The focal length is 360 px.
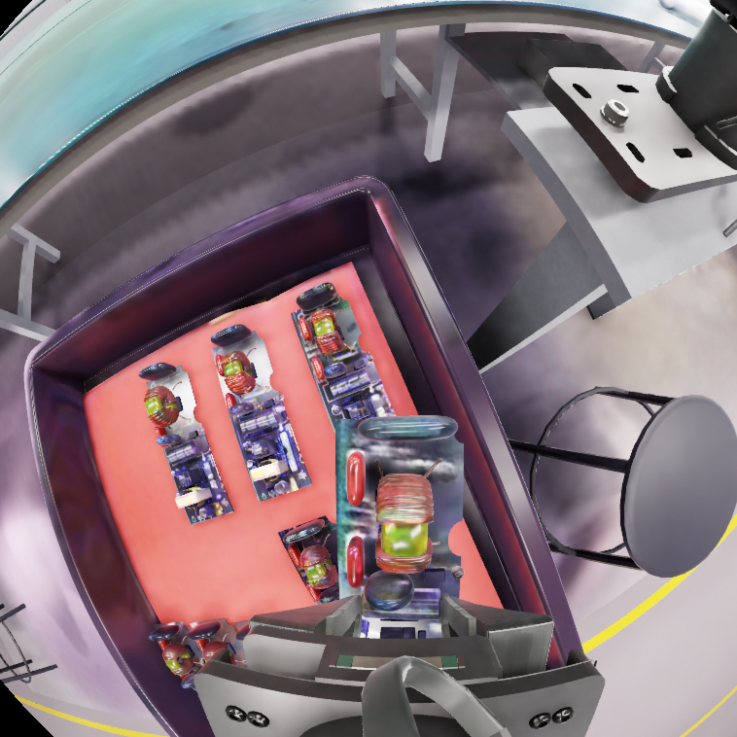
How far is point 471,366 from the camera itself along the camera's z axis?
0.885 ft

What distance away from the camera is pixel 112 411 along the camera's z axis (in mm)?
369

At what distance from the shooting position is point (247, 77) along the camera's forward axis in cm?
113.1

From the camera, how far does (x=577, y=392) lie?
83.9cm

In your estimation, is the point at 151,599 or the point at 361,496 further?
the point at 151,599

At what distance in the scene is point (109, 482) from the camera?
35.5cm

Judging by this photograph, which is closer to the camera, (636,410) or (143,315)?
(143,315)

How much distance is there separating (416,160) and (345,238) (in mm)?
821

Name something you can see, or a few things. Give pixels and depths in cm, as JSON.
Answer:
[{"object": "circuit board", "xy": [261, 413], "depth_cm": 33.6}]

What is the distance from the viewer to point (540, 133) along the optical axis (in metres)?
0.123

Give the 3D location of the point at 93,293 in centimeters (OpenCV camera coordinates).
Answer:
(-99.7, -25.7, 99.6)

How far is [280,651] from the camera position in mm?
76

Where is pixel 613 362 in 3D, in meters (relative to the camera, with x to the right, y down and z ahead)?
(0.694, -0.014, 0.843)

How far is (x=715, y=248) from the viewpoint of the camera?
0.109m

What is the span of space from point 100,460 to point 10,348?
4.667 feet

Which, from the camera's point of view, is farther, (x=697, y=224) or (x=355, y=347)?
(x=355, y=347)

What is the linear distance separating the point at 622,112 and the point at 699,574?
57.63 inches

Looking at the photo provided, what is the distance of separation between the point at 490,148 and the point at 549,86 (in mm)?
1133
